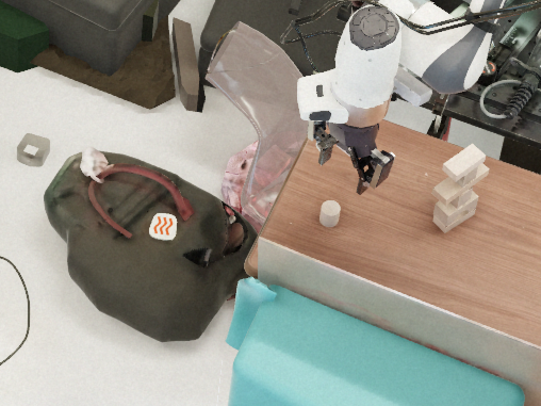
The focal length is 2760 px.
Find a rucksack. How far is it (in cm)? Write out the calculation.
Position in the image: (123, 238)
Edges: (102, 313), (179, 176)
Apparent span = √((179 − 102)² + (313 − 176)²) = 157 px
True span ≈ 28.1 cm
Depth = focal length × true span ÷ apparent span = 2760 × 28.1 ÷ 157 = 494.0 cm
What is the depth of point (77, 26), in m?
5.121
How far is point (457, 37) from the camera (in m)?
3.825
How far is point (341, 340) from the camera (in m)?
3.958
